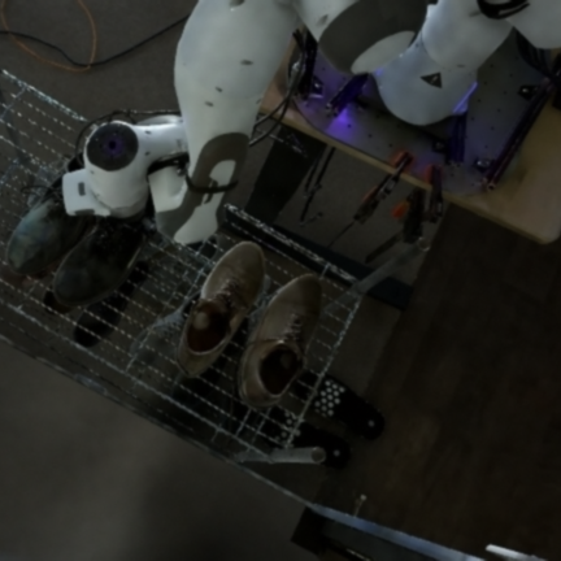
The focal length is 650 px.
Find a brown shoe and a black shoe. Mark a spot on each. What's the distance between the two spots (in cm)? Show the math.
Brown shoe: at (277, 329), depth ≈ 121.1 cm
Black shoe: at (101, 277), depth ≈ 119.3 cm
Difference across the image ≈ 33.6 cm
Depth difference = 121.1 - 119.3 = 1.8 cm
Distance = √(difference across the image² + depth difference²) = √(33.6² + 1.8²) = 33.6 cm
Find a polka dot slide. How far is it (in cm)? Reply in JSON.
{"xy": [361, 416], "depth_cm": 184.6}
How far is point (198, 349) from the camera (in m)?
1.22
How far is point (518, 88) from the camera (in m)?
1.21
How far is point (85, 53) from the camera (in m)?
2.01
